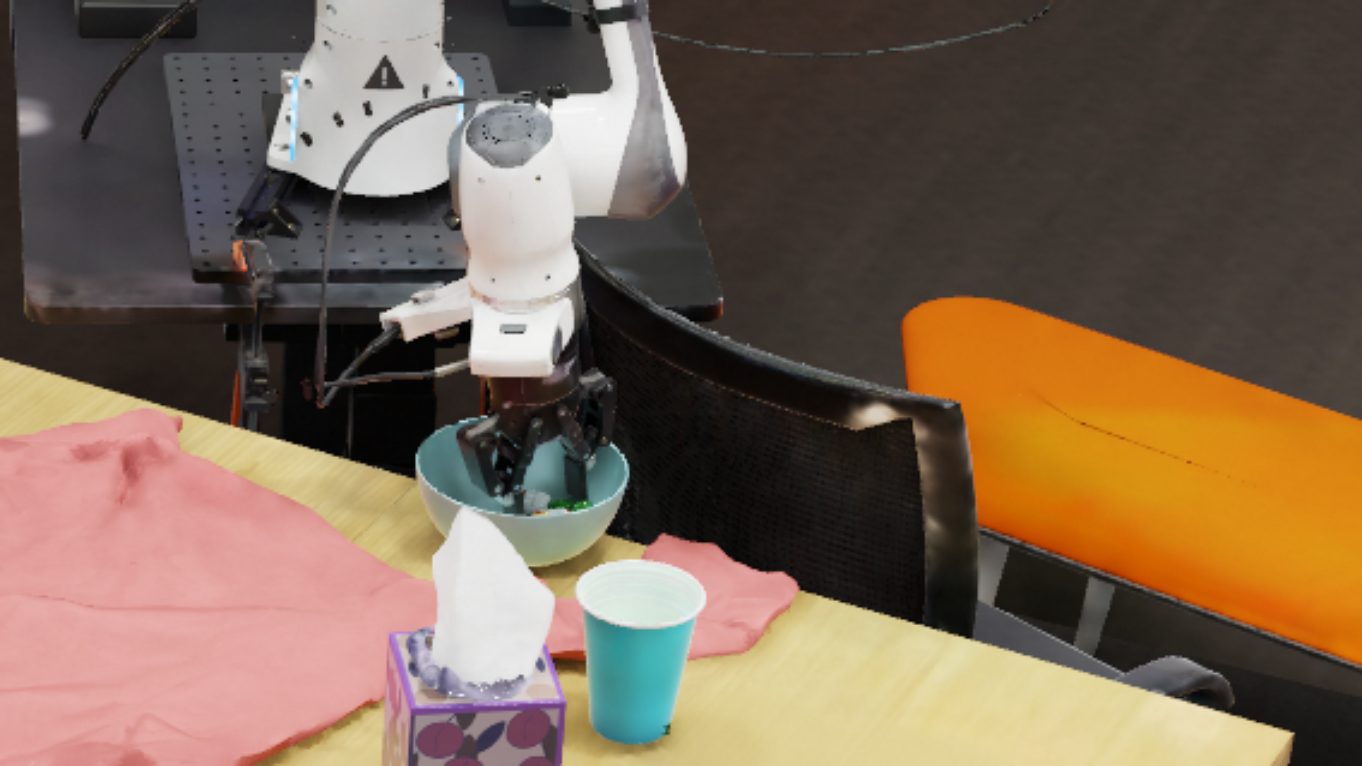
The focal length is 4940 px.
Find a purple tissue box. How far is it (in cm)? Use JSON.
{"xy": [488, 759], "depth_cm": 351.5}
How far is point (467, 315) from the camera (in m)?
3.910
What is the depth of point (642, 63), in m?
3.856
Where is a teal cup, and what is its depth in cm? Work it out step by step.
Location: (661, 608)
Opposite edges: (641, 560), (641, 743)
Size in the image = 743 - 560 = 183 px
Actual size ≈ 13.8 cm
Distance = focal length · actual size / size in the image = 4940 · 13.8 / 183 = 372.5 cm
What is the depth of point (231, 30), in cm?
470.2
